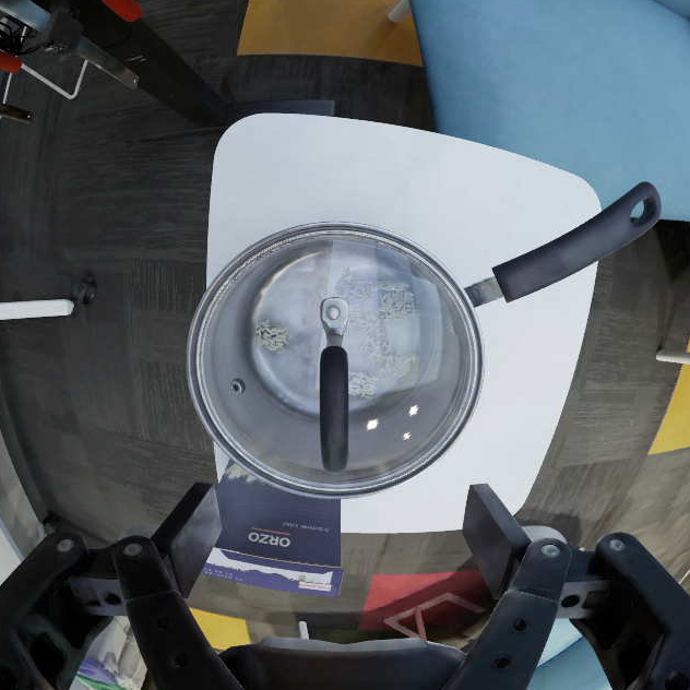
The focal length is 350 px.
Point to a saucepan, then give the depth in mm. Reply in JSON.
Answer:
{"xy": [584, 249], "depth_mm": 155}

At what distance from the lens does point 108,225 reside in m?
0.831

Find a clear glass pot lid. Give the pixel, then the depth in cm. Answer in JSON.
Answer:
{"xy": [289, 360], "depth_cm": 17.9}

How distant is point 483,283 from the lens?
187 mm

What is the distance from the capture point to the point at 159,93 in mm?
459

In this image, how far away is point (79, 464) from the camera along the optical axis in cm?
111.5

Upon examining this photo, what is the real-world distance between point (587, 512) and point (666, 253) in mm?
1156

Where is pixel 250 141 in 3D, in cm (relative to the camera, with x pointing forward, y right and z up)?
(23.9, -7.6, 16.2)

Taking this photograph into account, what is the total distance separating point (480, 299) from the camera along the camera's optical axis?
19.2 cm

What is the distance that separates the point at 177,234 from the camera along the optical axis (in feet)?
2.782

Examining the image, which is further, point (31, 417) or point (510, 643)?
point (31, 417)

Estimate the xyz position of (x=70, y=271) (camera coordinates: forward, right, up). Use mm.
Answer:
(870, -892, 227)

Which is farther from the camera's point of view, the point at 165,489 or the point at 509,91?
the point at 165,489

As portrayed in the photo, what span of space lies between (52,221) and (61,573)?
126.5cm

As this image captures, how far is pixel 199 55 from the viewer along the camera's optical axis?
0.680 metres

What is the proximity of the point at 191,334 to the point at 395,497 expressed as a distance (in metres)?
0.274

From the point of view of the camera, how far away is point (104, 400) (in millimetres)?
1012

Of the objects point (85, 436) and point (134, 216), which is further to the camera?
point (85, 436)

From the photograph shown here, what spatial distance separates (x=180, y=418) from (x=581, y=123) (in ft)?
4.085
